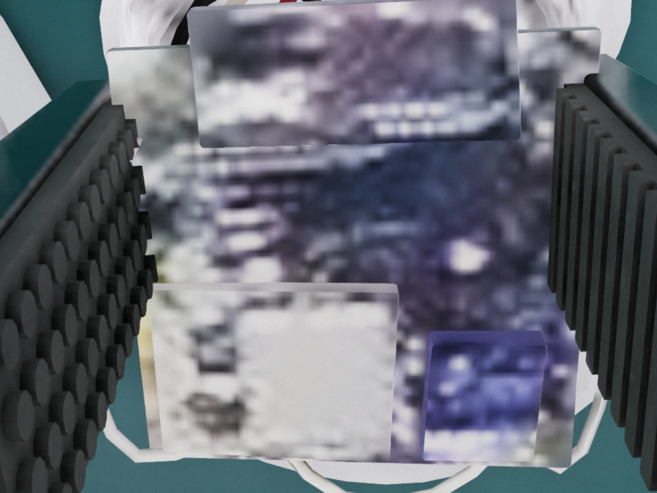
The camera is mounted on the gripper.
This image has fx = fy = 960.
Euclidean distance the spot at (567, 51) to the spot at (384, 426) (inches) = 2
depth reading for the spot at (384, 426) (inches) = 4
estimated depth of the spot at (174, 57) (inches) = 4
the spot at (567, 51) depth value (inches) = 4
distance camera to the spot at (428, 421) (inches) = 4
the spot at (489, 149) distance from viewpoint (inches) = 4
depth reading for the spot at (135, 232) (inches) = 4
